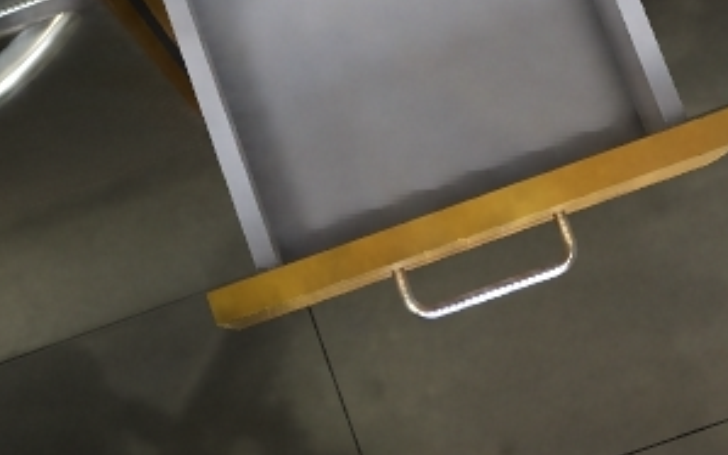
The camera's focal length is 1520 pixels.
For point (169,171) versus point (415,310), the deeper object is point (169,171).
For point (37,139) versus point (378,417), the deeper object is point (378,417).
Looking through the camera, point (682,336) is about 1.61 m away.
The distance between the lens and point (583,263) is 1.62 m.
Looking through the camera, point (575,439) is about 1.60 m away.
